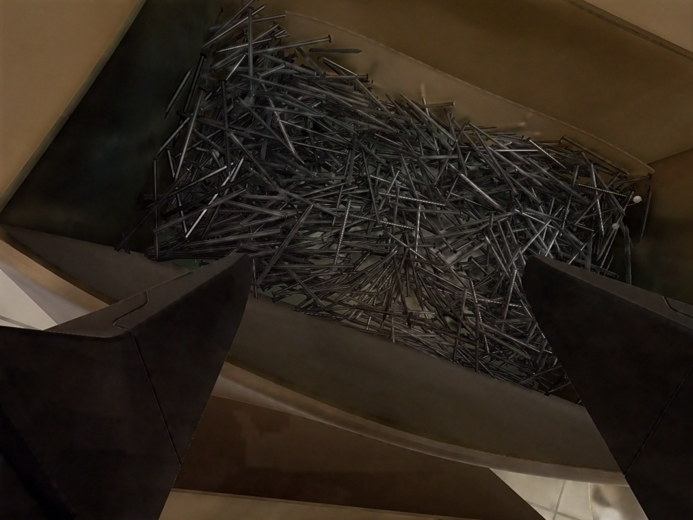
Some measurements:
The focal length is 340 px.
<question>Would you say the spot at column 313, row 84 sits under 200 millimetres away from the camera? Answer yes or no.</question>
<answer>no</answer>
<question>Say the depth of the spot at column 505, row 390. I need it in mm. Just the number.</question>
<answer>281</answer>
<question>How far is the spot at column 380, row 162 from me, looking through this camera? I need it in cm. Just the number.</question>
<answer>31.9</answer>
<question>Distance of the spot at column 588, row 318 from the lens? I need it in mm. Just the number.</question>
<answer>81</answer>
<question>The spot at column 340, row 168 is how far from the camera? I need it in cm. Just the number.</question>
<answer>31.9</answer>
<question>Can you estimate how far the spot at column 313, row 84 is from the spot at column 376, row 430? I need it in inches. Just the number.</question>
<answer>11.1</answer>
